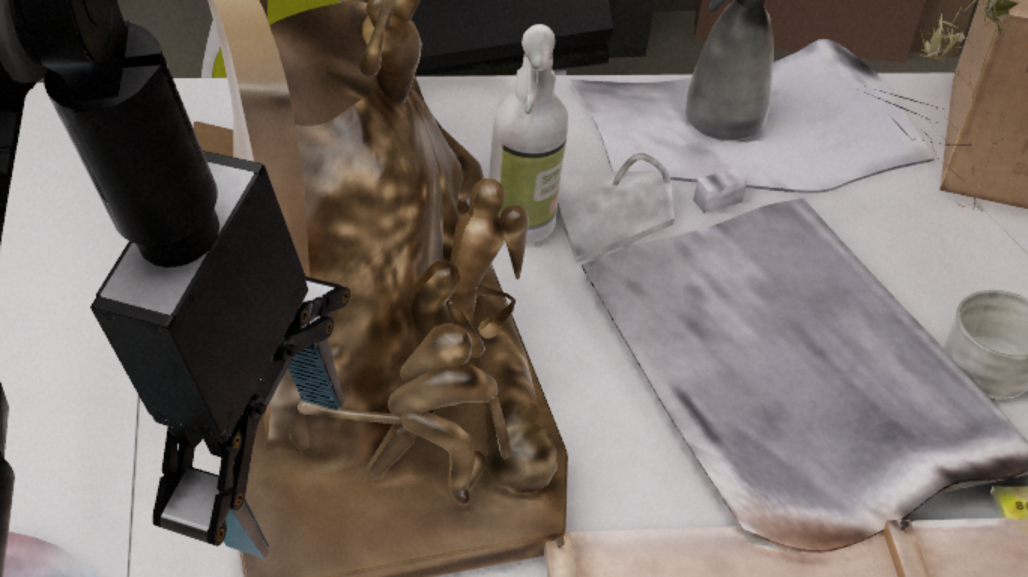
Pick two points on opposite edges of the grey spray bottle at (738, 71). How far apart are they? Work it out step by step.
Actual span ≈ 7.6 cm
Edges: (697, 63), (772, 79)
Apparent span = √((772 - 697)² + (79 - 63)²) = 77 px
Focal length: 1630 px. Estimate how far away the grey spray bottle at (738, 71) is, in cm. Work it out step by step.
Depth = focal length · actual span / apparent span = 1630 · 7.6 / 77 = 160.9 cm
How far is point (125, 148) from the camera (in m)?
0.627
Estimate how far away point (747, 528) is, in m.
1.303
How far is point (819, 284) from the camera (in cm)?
150.8
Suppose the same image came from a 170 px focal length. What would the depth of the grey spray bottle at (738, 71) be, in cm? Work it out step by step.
Depth = focal length · actual span / apparent span = 170 · 7.6 / 77 = 16.8 cm
